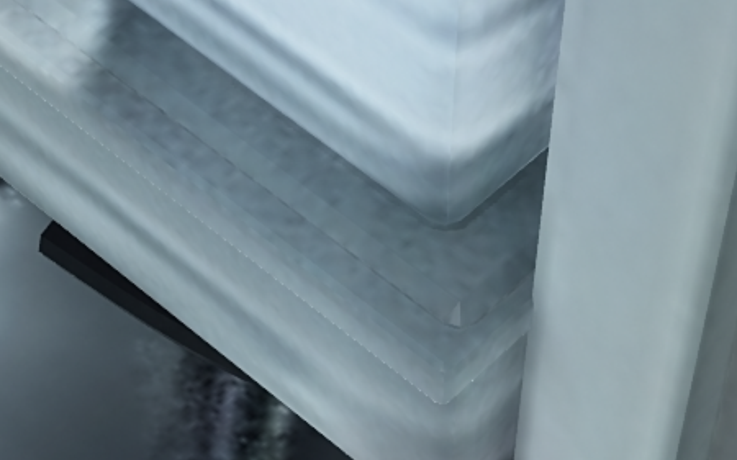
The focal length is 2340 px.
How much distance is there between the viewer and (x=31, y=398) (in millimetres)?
408

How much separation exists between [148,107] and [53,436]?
21.4 cm

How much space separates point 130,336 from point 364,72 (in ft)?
0.80

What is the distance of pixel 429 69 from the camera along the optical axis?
172 mm

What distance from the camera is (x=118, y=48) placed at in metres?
0.20

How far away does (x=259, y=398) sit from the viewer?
1.339 ft

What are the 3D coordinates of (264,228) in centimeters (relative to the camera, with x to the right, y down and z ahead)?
(-0.8, 0.0, 18.9)

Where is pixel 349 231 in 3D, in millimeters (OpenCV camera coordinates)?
(-1, 0, 188)

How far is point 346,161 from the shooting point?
19.2cm

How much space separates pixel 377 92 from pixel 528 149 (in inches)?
0.59

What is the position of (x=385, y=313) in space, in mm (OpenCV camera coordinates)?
(1, 7, 184)

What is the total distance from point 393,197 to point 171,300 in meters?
0.04

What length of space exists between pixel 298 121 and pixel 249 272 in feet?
0.05

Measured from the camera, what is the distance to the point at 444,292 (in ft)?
0.60

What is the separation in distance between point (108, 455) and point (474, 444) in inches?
8.37

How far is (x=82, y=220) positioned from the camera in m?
0.22

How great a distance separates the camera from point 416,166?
0.596ft

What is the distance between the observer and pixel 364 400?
0.655ft
